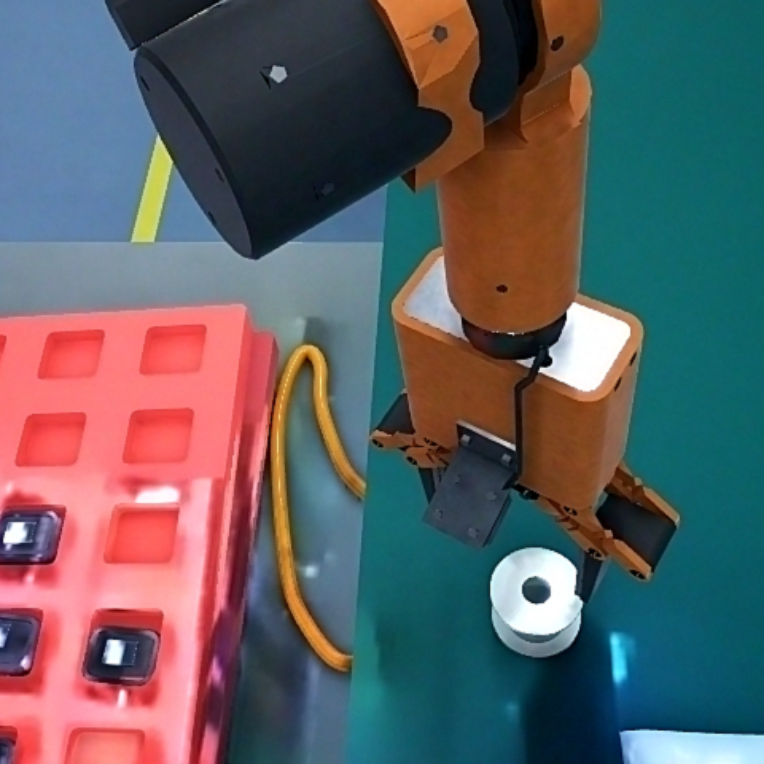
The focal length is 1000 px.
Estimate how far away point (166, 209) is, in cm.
188.0
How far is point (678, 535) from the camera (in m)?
0.590
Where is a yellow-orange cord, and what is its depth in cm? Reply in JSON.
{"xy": [277, 468], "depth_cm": 78.2}
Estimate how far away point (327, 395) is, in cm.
82.4
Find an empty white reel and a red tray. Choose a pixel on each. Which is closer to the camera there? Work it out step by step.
Empty white reel: pixel (532, 605), depth ≈ 54.1 cm
Red tray: pixel (258, 414), depth ≈ 76.6 cm
Depths: 54.1 < 76.6
Answer: empty white reel
